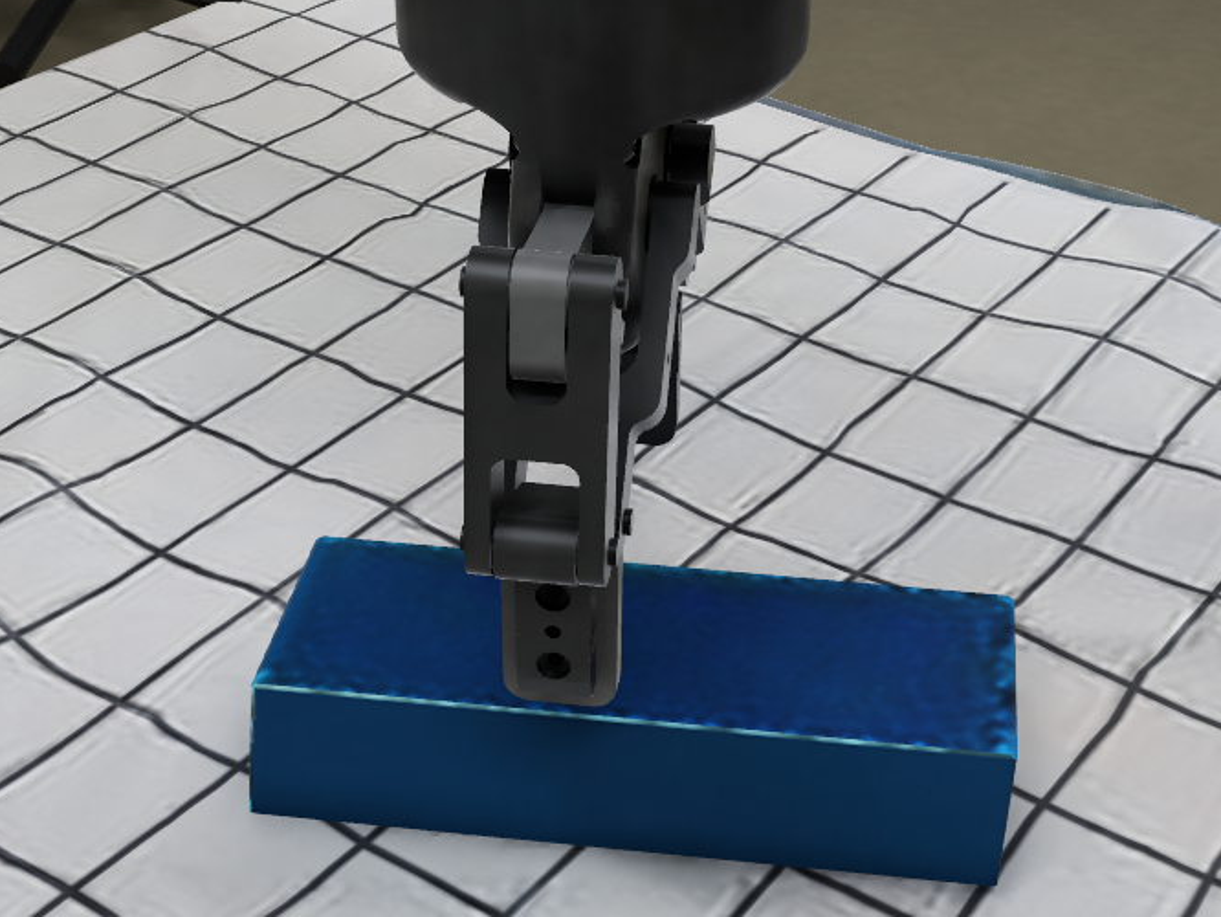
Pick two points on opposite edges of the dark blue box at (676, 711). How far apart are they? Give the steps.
Physical size ≈ 15.7 cm
Edges: (257, 673), (1017, 742)
Apparent size = sqrt((1017 - 257)^2 + (742 - 673)^2) = 763 px
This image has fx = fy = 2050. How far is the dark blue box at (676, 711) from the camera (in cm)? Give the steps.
Distance = focal length * physical size / apparent size = 2050 * 15.7 / 763 = 42.2 cm
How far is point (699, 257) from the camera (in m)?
0.659
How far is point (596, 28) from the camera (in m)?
0.333
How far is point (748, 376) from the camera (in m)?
0.598
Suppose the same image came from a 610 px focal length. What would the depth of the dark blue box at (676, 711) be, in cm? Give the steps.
Distance = focal length * physical size / apparent size = 610 * 15.7 / 763 = 12.6 cm
